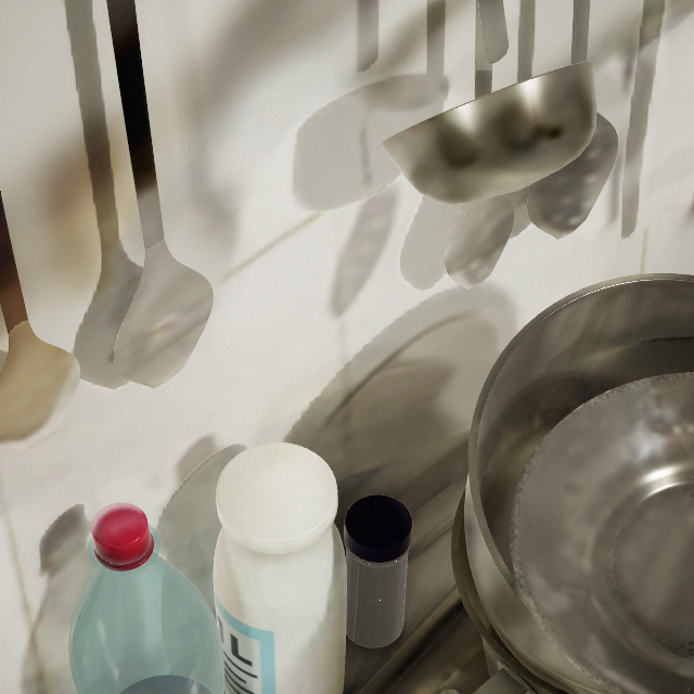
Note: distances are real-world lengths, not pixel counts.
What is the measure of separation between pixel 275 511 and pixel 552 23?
31.5 cm

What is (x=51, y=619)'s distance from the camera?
1.386 m

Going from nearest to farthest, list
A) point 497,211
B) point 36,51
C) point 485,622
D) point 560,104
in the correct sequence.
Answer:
point 36,51
point 560,104
point 497,211
point 485,622

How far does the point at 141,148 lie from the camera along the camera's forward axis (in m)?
1.155

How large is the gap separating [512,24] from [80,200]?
303mm

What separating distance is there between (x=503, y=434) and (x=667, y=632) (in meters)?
0.183

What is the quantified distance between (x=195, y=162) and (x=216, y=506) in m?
0.278

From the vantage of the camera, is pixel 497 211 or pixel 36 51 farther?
pixel 497 211

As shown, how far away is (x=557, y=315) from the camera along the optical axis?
1.384m

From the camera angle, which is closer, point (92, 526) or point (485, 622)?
point (92, 526)

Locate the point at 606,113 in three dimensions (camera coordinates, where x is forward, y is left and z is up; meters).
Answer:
(1.502, -0.157, 0.141)

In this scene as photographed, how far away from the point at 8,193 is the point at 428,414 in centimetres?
47.8

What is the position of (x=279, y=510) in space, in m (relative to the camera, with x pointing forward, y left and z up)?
(1.367, 0.037, -0.090)

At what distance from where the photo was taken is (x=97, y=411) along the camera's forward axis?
1.300 metres

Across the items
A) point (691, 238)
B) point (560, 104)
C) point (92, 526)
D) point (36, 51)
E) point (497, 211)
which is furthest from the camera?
point (691, 238)

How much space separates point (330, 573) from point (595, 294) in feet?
0.711

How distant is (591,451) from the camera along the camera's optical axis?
4.531ft

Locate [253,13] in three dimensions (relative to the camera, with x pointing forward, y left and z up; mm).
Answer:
(1199, 45, 161)

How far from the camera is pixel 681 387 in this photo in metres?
1.404

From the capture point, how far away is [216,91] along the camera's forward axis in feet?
3.984

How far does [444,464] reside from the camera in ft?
5.305

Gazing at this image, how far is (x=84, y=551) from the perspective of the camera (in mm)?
1369
